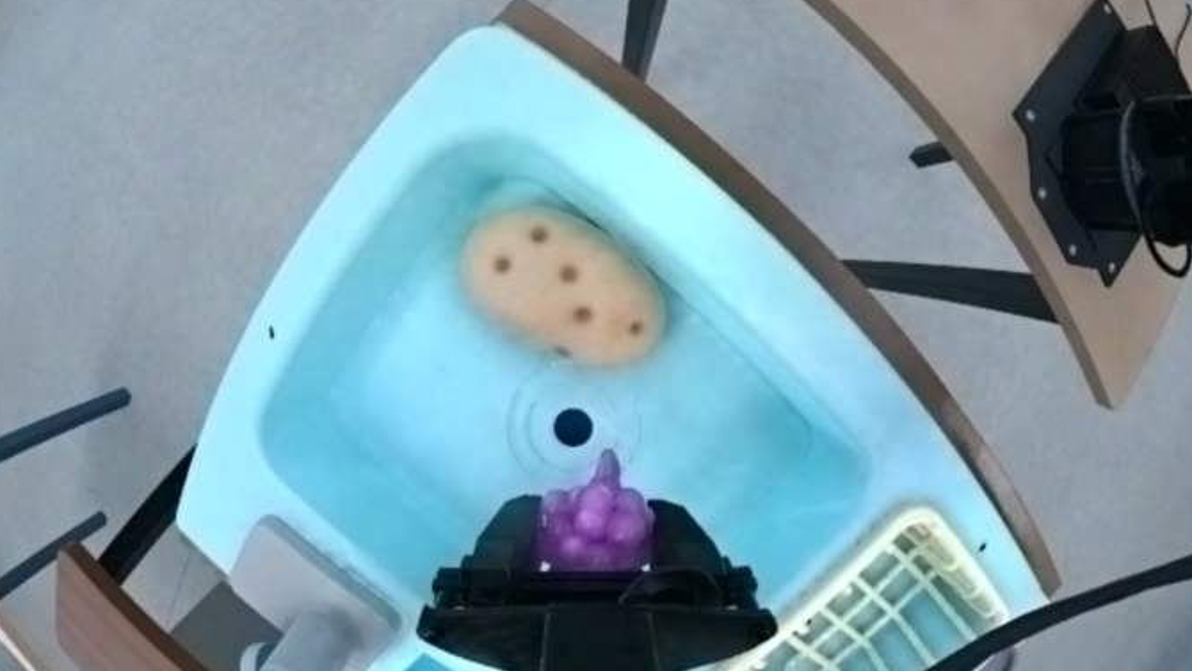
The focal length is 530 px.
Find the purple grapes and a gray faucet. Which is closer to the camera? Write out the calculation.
Purple grapes: pixel (591, 520), depth ≈ 16.3 cm
Gray faucet: pixel (265, 565), depth ≈ 18.7 cm
Compare the depths: 16.3 < 18.7
Closer: purple grapes
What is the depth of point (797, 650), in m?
0.27
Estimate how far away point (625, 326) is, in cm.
19.3
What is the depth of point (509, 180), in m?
0.21
